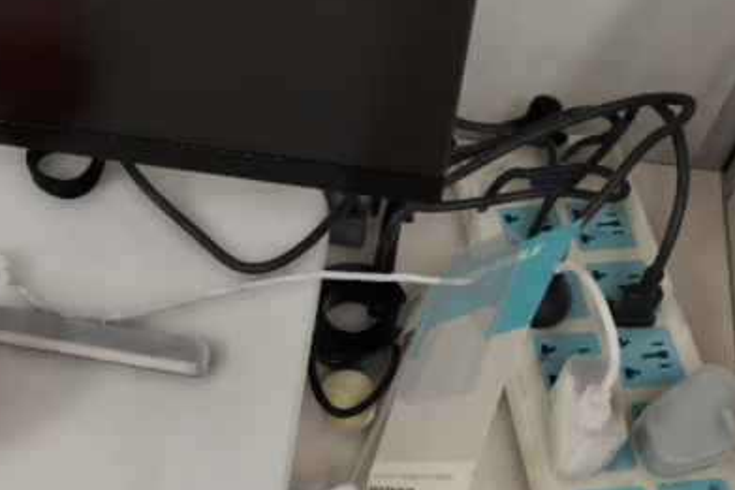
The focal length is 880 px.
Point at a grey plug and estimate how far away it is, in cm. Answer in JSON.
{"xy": [707, 402], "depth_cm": 42.0}
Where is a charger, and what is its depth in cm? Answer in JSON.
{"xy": [576, 421], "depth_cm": 39.7}
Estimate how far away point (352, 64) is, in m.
0.31
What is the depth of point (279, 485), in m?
0.40
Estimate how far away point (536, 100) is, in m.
0.50
